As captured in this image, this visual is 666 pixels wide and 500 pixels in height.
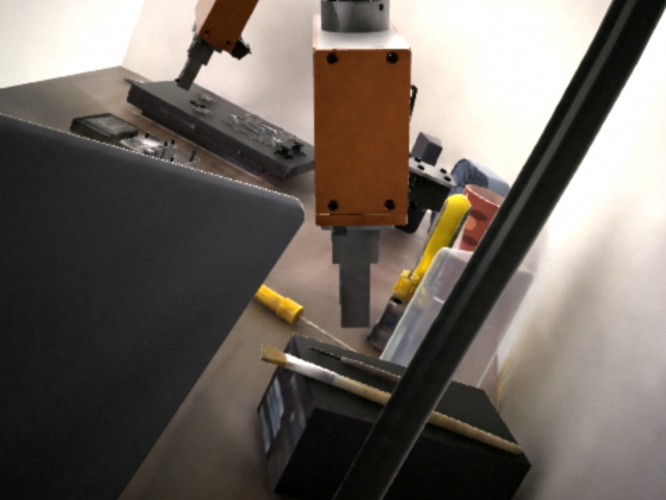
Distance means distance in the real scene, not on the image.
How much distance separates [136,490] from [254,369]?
0.192 m

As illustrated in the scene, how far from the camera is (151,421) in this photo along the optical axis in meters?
0.292

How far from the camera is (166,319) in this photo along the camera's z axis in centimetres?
26.1

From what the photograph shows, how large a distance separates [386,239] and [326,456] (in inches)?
24.04

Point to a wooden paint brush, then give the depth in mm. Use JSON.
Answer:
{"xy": [320, 373], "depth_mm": 542}

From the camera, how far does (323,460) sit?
1.734ft

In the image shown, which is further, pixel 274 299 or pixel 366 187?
pixel 274 299

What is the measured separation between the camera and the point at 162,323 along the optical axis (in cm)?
26.2

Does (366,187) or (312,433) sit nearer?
(366,187)

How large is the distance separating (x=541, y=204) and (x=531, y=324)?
0.621m

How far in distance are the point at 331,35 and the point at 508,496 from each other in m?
0.308

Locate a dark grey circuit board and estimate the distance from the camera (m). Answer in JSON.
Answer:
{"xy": [249, 120], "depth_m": 1.220}

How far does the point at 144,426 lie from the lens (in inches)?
11.54

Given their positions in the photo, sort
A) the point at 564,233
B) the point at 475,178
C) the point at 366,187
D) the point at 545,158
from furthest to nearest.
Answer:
the point at 475,178, the point at 564,233, the point at 366,187, the point at 545,158

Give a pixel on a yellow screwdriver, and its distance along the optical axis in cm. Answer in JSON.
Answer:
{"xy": [264, 293], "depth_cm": 76.7}

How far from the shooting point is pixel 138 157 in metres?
0.223

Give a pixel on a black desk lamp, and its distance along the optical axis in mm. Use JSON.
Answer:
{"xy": [535, 187], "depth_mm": 217}

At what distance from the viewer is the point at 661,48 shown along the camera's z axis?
84.0 centimetres

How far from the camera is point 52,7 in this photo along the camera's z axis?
2.402 meters

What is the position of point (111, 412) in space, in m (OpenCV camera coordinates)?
(-0.069, 0.051, 0.284)

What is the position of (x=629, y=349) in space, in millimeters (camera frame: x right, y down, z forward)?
(168, 57, 518)
